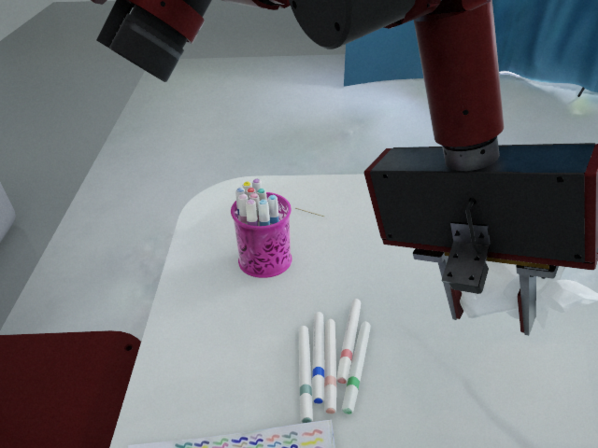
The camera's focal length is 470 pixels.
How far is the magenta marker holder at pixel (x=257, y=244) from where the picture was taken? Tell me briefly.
It's 648 millimeters away.
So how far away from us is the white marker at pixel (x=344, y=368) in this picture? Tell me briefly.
The camera is 552 millimeters from the white marker at pixel (x=344, y=368).
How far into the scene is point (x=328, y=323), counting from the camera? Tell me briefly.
Roughly 605 millimeters.
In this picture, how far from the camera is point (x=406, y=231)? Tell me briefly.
I'd estimate 386 millimeters.
